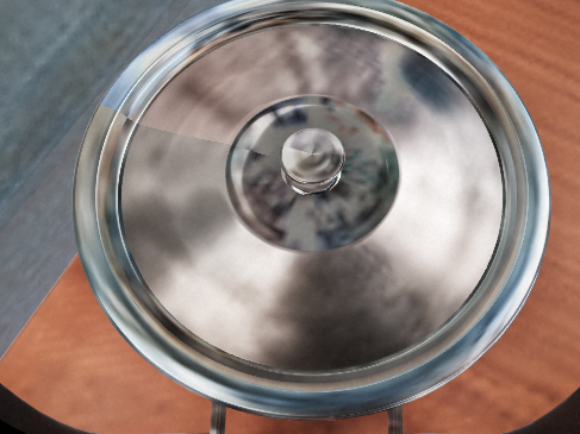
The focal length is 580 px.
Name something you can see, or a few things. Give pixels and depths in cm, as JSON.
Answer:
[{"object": "silver lid", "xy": [401, 256], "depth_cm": 11.4}]

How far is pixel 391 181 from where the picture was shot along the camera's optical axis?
0.389 feet

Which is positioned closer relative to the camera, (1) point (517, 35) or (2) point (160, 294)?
(2) point (160, 294)

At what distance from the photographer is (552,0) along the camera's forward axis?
0.586 ft

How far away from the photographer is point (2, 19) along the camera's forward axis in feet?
0.67

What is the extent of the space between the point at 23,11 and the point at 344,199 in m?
0.16

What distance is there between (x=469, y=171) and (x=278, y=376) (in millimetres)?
58

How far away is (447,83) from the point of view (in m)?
0.13

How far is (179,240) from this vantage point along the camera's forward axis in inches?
4.64

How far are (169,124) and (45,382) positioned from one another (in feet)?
0.22

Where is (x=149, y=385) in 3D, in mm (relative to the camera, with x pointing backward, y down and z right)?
(-138, 40, -33)

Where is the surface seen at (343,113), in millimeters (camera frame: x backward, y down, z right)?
(-125, -22, 12)

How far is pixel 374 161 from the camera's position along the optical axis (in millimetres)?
120

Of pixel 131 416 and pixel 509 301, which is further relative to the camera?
pixel 131 416

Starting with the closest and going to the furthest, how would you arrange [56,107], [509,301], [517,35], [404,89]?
1. [509,301]
2. [404,89]
3. [517,35]
4. [56,107]

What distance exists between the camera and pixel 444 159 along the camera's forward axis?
122mm

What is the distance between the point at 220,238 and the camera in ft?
0.38

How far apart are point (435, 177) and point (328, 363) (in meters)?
0.04
